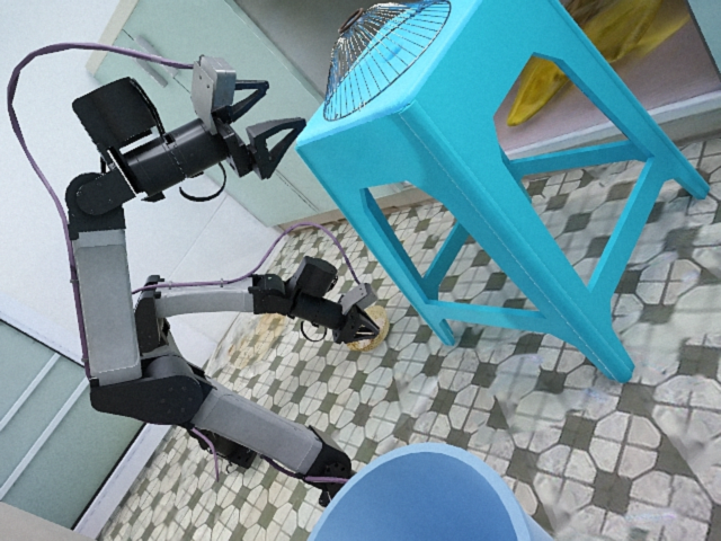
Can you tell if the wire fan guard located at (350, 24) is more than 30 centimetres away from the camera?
yes
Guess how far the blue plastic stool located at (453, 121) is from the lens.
57 centimetres
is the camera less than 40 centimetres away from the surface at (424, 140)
no
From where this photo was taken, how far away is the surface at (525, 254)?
62 centimetres
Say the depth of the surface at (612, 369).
69 centimetres
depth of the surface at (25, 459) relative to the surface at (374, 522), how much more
80 centimetres
